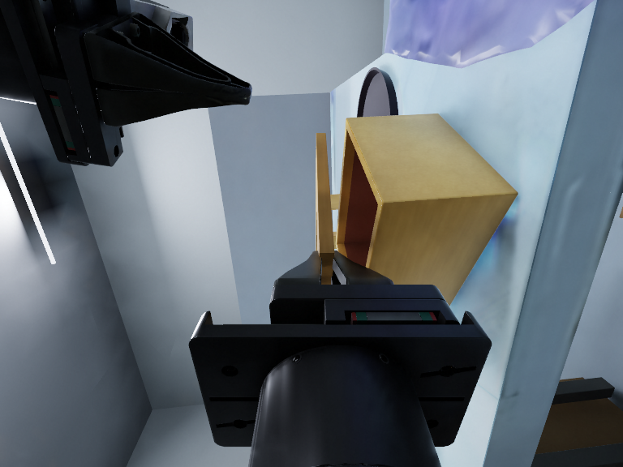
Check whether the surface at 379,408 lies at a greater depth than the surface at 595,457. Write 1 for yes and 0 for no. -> 0
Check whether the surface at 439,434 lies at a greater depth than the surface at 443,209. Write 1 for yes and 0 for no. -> 0
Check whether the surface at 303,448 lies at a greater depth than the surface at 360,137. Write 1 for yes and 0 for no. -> 0
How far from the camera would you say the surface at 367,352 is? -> 9.5cm.
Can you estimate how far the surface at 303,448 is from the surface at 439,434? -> 7.8cm.
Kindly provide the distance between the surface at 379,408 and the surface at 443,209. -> 13.2cm.
